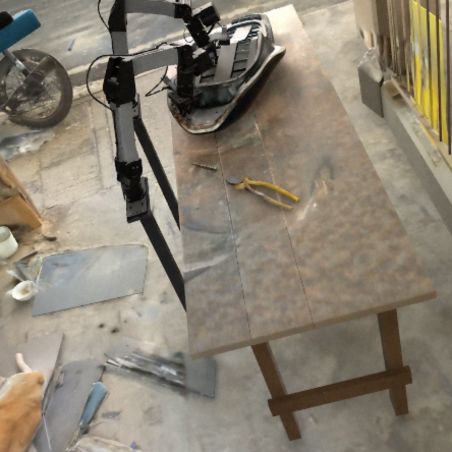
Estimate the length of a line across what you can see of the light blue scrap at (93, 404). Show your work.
True span ≈ 19.2 cm
Edges: (87, 425), (101, 381)
Span in pixels = √((101 - 87)² + (425 - 381)²) = 46 px
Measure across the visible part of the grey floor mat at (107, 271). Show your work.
True span ≈ 60.2 cm
Edges: (37, 286), (146, 264)
Span in pixels = √((146 - 37)² + (286 - 264)²) = 111 px
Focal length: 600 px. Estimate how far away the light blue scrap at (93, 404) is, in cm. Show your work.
Depth = focal length · true span / span in pixels = 600 · 19.2 / 46 = 250.4 cm
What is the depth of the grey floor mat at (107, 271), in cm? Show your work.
Depth = focal length · true span / span in pixels = 600 · 60.2 / 111 = 325.4 cm
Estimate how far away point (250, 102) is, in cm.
212.7
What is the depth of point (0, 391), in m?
2.52
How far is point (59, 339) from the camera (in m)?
2.82
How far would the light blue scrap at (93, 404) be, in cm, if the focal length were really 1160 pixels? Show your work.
Depth = focal length · true span / span in pixels = 1160 · 19.2 / 46 = 484.2 cm
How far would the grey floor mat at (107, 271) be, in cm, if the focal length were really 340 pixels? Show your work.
Depth = focal length · true span / span in pixels = 340 · 60.2 / 111 = 184.4 cm
